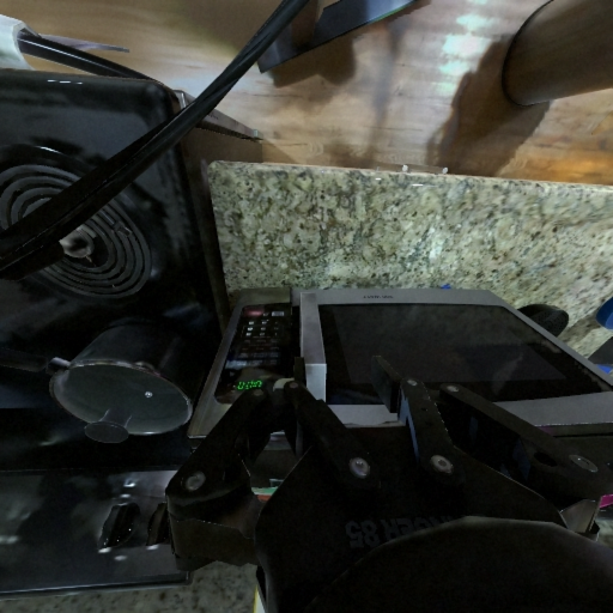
Question: Estimate the true distance between the stove knob at (122, 529) and the pot lid at (101, 390). Reply in plain English.
Answer: The Euclidean distance from the stove knob at (122, 529) to the pot lid at (101, 390) measures 9.0 in.

Question: Estimate the true distance between the oven door handle at (56, 52) and the dark pot at (171, 347). Reply in plain English.
Answer: The Euclidean distance from the oven door handle at (56, 52) to the dark pot at (171, 347) measures 15.5 in.

Question: Estimate the true distance between pixel (569, 485) and pixel (516, 92). Reply in plain English.
Answer: The Euclidean distance from pixel (569, 485) to pixel (516, 92) measures 57.4 in.

Question: Estimate the true distance between pixel (556, 362) and pixel (243, 238). Reply in plain English.
Answer: The Euclidean distance from pixel (556, 362) to pixel (243, 238) measures 18.8 in.

